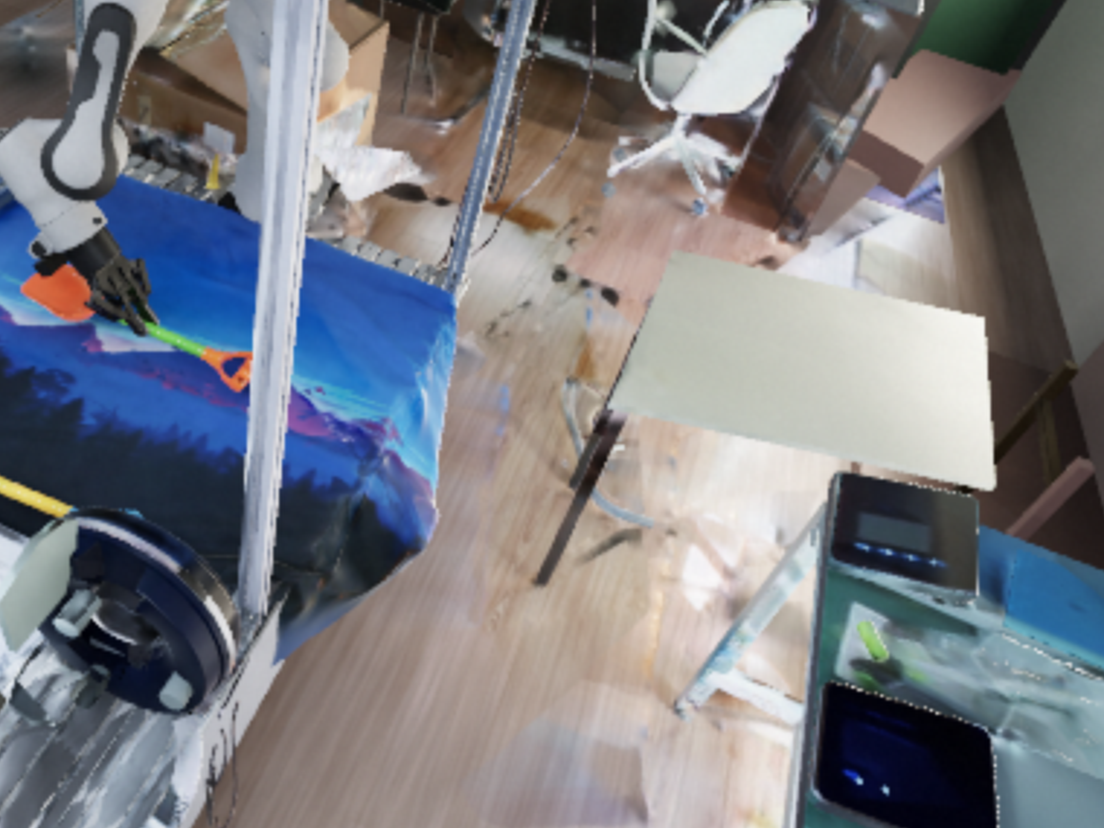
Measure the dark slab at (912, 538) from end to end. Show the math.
Physical size ≈ 24.3 cm
Opposite edges: (831, 522), (978, 551)
Size in the image = √((978 − 831)² + (551 − 522)²) = 150 px
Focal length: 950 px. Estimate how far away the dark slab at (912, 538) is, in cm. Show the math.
Depth = focal length × physical size / size in the image = 950 × 24.3 / 150 = 153.9 cm
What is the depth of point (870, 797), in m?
1.153
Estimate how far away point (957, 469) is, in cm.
179.9
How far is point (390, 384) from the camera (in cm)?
155.8
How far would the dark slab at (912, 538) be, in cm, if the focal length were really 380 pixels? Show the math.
Depth = focal length × physical size / size in the image = 380 × 24.3 / 150 = 61.6 cm
